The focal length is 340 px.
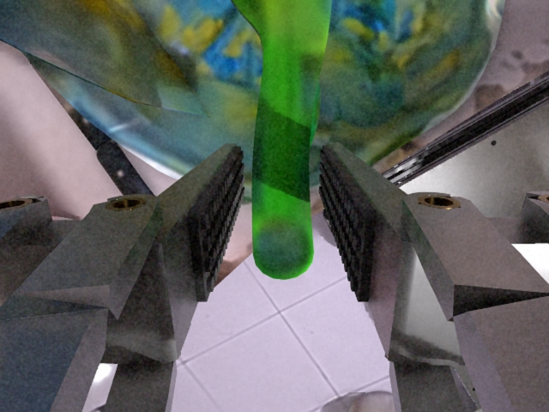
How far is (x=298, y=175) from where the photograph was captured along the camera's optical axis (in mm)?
124

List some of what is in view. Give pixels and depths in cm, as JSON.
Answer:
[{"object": "green spatula", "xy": [298, 64], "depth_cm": 14.2}]

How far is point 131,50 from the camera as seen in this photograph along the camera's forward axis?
9.26 inches

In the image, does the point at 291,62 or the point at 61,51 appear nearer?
the point at 291,62

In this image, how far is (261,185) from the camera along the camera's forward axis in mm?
121

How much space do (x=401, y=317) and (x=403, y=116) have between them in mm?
243

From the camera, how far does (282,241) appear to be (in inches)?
4.62

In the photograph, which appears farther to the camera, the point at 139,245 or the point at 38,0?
the point at 38,0

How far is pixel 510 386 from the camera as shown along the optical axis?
0.067 feet

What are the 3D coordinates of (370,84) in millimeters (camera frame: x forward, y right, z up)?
(263, 74, 94)

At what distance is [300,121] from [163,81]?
158 millimetres

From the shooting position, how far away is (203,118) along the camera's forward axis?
0.908 feet

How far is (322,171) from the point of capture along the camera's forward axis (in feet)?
0.41

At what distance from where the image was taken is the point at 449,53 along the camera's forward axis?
252 mm

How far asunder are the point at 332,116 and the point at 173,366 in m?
0.24

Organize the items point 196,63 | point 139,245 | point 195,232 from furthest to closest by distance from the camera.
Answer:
point 196,63
point 195,232
point 139,245

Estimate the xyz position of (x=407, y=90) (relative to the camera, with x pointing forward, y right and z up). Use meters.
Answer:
(0.261, 0.102, 0.089)

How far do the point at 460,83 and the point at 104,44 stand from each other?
25.0 cm
